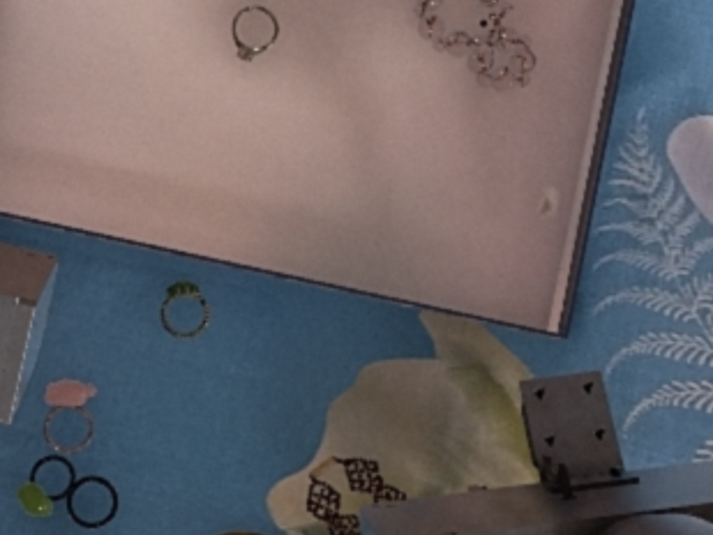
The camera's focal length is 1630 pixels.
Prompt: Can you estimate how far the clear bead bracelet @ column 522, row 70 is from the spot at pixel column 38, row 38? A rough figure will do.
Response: 21 centimetres

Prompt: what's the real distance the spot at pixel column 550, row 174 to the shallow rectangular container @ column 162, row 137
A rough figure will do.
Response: 17 centimetres

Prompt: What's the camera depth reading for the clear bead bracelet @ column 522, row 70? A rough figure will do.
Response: 72 centimetres

